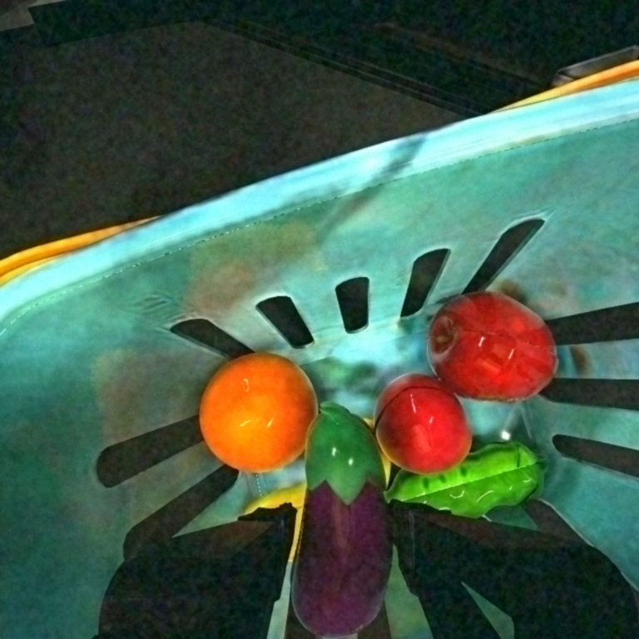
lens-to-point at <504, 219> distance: 0.109 m.
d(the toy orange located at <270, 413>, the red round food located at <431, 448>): 0.073 m.
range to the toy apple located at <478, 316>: 0.149 m.
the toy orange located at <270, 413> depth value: 0.145 m.
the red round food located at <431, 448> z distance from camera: 0.147 m.
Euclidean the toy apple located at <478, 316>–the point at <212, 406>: 0.127 m.
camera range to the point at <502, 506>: 0.179 m.
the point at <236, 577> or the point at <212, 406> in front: The point at <236, 577>.
